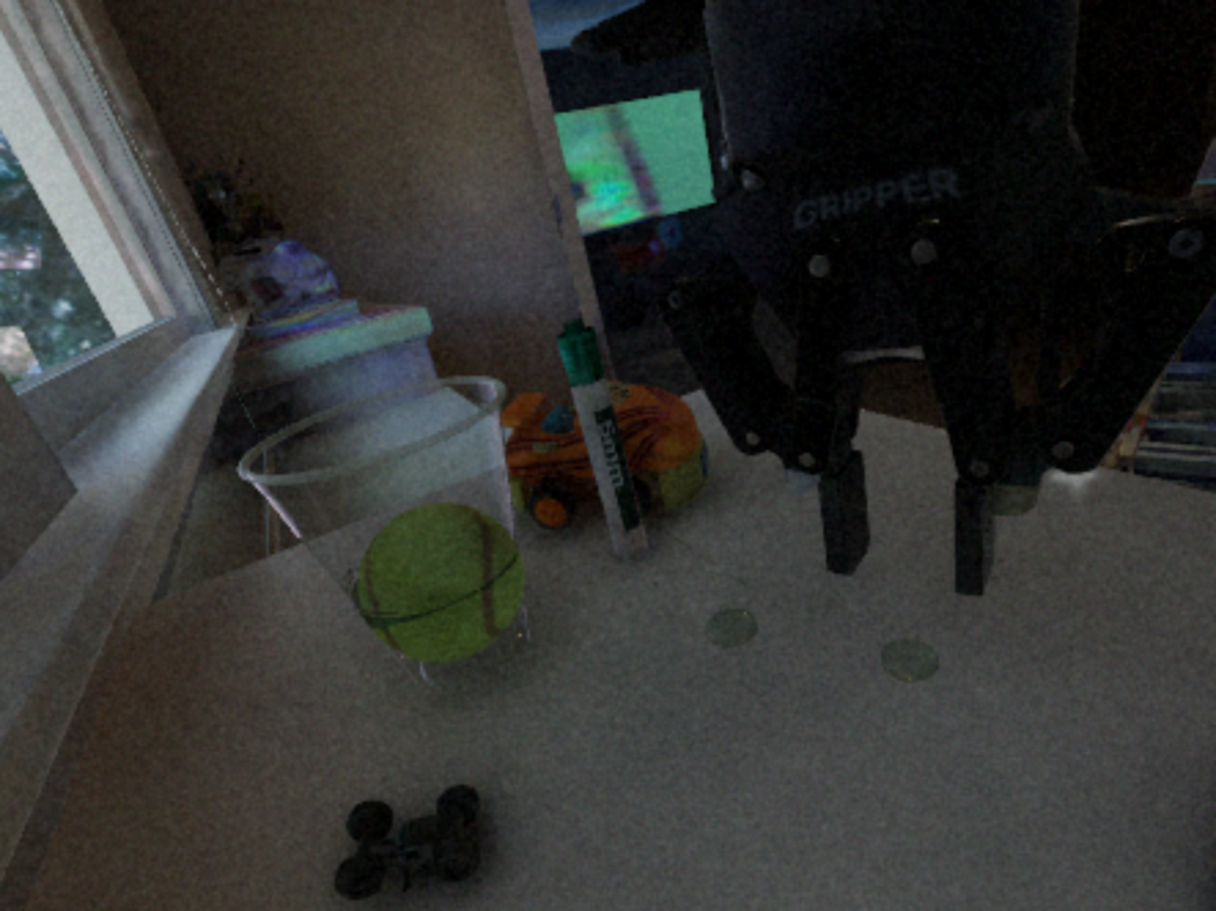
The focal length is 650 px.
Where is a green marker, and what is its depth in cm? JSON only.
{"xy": [605, 459], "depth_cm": 30.3}
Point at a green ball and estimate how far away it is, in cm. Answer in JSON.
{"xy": [418, 635], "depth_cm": 23.9}
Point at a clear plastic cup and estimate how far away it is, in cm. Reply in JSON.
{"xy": [404, 519], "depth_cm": 21.3}
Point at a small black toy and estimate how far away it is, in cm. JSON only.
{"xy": [366, 821], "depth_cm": 19.1}
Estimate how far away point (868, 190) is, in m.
0.15
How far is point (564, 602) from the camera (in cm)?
30.7
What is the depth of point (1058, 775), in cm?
18.0
